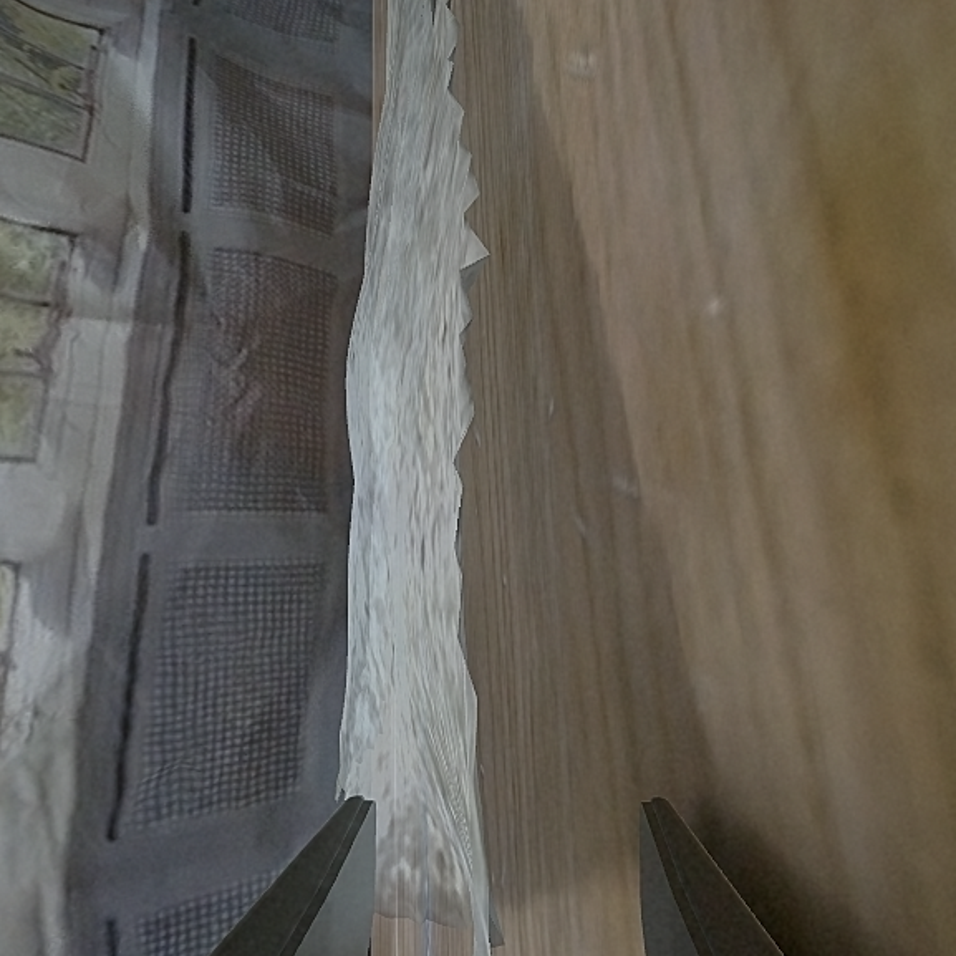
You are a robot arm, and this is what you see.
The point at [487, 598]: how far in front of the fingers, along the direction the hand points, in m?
0.084 m.
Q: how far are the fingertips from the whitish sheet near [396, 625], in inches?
3.6 in.
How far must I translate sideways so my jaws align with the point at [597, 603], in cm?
Right 1.2 cm.
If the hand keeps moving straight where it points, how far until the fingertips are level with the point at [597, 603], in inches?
1.0 in.
